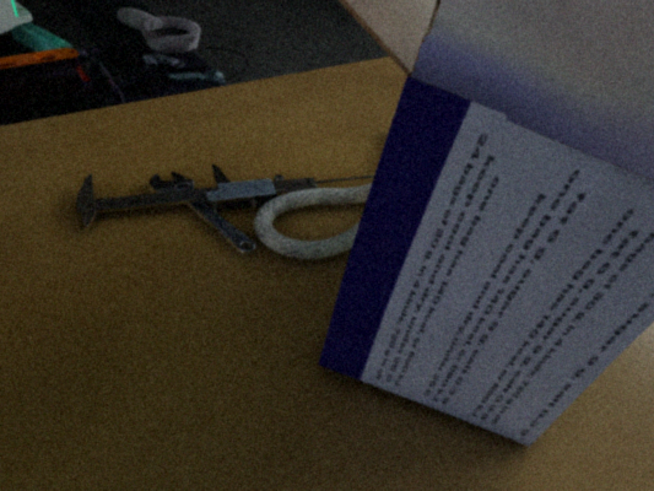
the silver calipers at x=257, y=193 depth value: 50.6 cm
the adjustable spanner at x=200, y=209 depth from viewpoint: 48.6 cm
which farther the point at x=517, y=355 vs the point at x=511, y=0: the point at x=517, y=355
